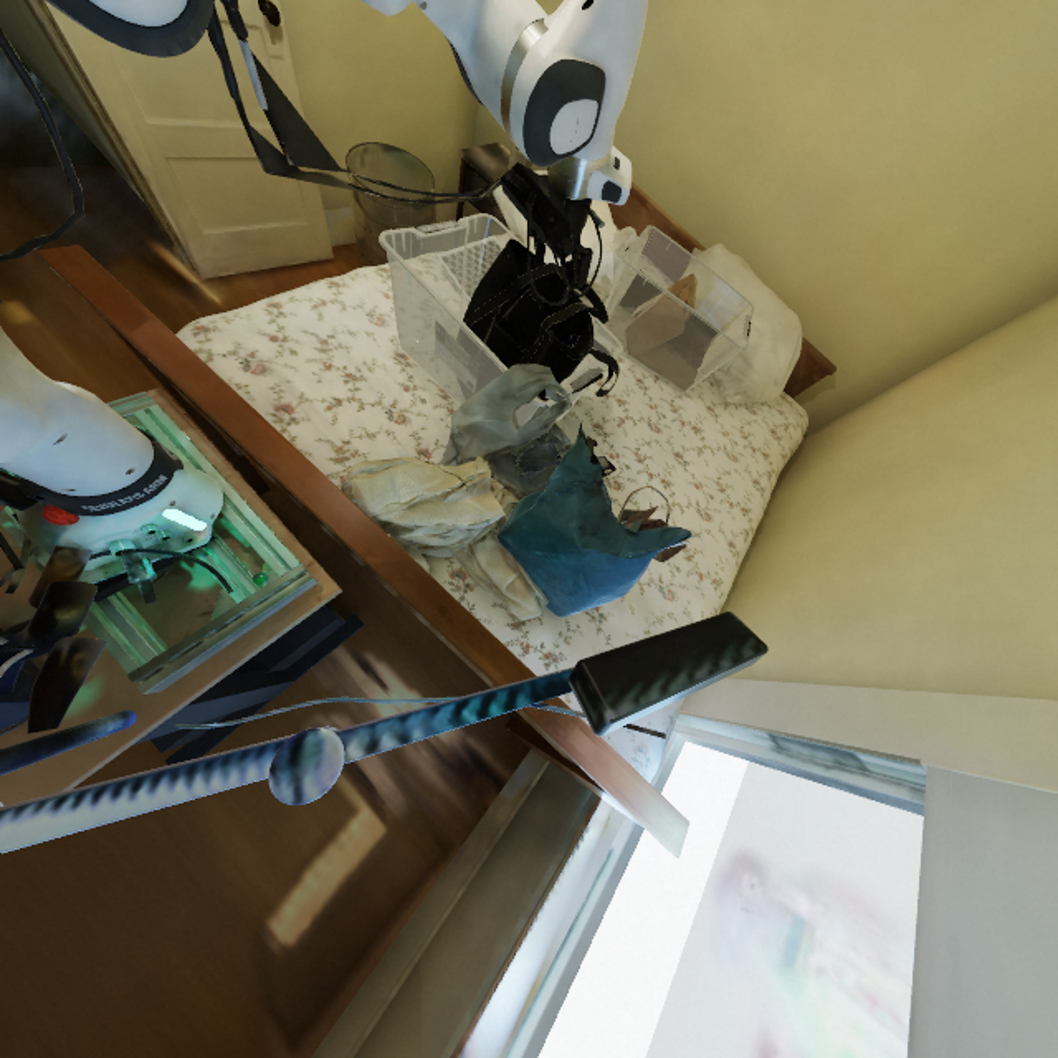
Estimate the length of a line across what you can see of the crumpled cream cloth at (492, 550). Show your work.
Actual size ≈ 46.1 cm
Opposite edges: (394, 458), (548, 603)
Size in pixels = √((548 − 394)² + (603 − 458)²) = 212 px
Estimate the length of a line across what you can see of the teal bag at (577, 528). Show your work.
Actual size ≈ 27.5 cm
Opposite edges: (538, 491), (635, 583)
Size in pixels = √((635 − 538)² + (583 − 491)²) = 134 px
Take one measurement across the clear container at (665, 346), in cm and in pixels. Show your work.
Actual size ≈ 49.4 cm
Opposite edges: (618, 273), (729, 358)
Size in pixels = √((729 − 618)² + (358 − 273)²) = 140 px
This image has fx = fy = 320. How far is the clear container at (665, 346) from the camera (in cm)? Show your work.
Depth = focal length × actual size / size in pixels = 320 × 49.4 / 140 = 112.9 cm
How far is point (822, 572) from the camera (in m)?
0.928
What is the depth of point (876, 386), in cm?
157.6
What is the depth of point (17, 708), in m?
0.404
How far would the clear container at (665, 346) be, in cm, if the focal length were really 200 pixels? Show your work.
Depth = focal length × actual size / size in pixels = 200 × 49.4 / 140 = 70.6 cm
